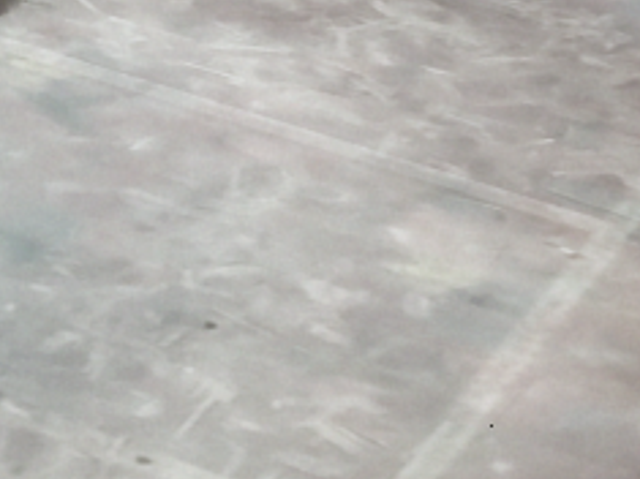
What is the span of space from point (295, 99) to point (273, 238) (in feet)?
0.245

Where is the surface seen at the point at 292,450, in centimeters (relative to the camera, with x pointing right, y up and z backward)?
(-0.6, -4.5, -59.7)

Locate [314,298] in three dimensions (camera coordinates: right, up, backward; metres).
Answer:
(-0.001, -0.013, -0.652)

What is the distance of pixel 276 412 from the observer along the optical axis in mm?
609

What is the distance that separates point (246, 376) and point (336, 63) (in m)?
0.162

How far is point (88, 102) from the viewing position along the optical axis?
2.382 feet

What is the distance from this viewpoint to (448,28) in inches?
30.99

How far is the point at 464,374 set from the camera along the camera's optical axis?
24.83 inches

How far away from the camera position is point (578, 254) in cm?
68.3

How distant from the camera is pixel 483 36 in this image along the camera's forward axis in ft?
2.575

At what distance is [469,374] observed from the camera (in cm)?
63.1

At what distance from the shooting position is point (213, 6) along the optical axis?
0.784 m

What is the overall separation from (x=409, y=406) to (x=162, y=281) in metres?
0.071

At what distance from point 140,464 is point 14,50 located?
7.62 inches

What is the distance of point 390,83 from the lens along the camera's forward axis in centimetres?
75.4

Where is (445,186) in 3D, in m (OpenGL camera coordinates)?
(0.031, 0.013, -0.706)
